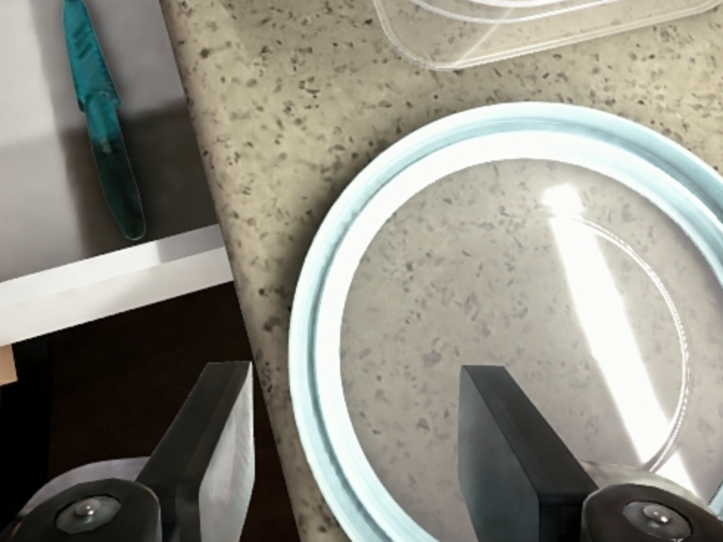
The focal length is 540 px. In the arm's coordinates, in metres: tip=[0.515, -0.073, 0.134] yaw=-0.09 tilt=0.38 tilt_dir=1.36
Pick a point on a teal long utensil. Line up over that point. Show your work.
Teal long utensil: pixel (117, 184)
Going straight down, the gripper lands at: (330, 391)
Error right in the image ~ -0.126 m
Error up in the image ~ 0.116 m
Image right, in the arm's axes = (cos(yaw), sin(yaw)) = (cos(-0.09), sin(-0.09)) = (0.996, -0.090)
Image up, in the arm's axes = (-sin(yaw), cos(yaw)) = (0.090, 0.996)
Move = error right * image right + error up * image up = -0.126 * (0.996, -0.090) + 0.116 * (0.090, 0.996) = (-0.115, 0.127) m
Target = tip + move = (0.515, -0.073) + (-0.115, 0.127) = (0.400, 0.054) m
Length of the move = sqrt((-0.115)**2 + 0.127**2) = 0.171 m
Lined up before the move (within 0.02 m)? 0.171 >= 0.02, so no
